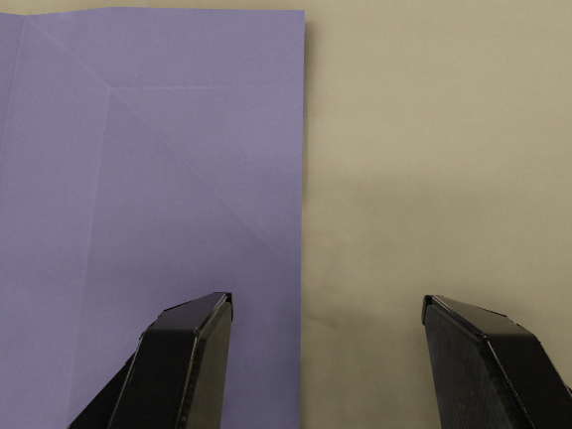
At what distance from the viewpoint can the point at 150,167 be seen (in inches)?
5.77

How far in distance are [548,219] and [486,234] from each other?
0.64 inches

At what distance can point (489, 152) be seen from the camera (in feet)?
0.494

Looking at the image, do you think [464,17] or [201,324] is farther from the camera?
[464,17]

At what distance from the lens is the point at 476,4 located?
16.5cm

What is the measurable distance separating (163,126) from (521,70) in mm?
94

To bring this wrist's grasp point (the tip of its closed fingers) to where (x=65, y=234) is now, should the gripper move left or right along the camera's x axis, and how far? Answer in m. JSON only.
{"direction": "left", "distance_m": 0.058}

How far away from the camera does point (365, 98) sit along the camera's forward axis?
155mm

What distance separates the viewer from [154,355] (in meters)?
0.076

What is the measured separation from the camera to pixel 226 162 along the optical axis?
0.485 ft

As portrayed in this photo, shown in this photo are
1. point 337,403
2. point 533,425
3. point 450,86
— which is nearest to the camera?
point 533,425

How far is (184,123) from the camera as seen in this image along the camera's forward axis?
0.150 meters

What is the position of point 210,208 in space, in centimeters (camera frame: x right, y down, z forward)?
(-1.8, -0.2, 14.4)

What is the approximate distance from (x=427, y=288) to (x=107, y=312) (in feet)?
0.236

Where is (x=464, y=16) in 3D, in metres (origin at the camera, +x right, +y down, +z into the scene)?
(0.048, -0.054, 0.163)

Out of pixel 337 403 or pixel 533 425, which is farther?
pixel 337 403

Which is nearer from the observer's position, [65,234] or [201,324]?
[201,324]

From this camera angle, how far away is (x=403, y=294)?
139mm

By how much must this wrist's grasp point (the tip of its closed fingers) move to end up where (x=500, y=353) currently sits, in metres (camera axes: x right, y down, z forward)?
(0.020, 0.001, -0.035)

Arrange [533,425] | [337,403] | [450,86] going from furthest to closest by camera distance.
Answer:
[450,86] > [337,403] > [533,425]

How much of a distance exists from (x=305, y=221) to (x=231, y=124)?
0.030 m

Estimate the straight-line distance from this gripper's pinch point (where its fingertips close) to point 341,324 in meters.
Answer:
0.027

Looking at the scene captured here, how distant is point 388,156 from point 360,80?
22 mm

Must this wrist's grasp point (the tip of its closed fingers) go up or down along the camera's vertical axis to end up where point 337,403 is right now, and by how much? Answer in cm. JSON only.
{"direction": "down", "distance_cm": 2.4}

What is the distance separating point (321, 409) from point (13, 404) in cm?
6.5

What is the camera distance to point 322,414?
13.1 centimetres

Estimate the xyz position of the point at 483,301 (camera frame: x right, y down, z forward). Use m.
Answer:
(0.046, 0.020, 0.139)
